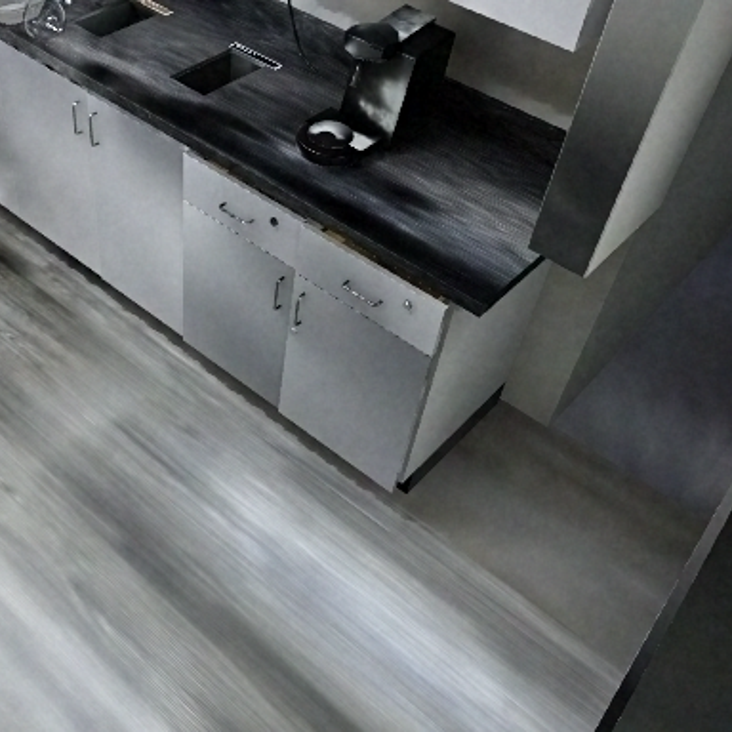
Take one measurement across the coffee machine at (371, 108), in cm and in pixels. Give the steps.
Physical size ≈ 45.6 cm
Opposite edges: (345, 165), (420, 9)
Size in pixels = √((420 - 345)² + (165 - 9)²) = 173 px
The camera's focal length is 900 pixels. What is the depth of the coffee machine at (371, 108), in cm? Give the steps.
Distance from the camera = focal length · physical size / size in pixels = 900 · 45.6 / 173 = 237.2 cm
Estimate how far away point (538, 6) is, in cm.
183.3
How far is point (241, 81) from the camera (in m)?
2.58
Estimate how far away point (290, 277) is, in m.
2.36
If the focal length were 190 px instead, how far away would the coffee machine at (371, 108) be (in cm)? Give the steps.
Distance from the camera = focal length · physical size / size in pixels = 190 · 45.6 / 173 = 50.1 cm
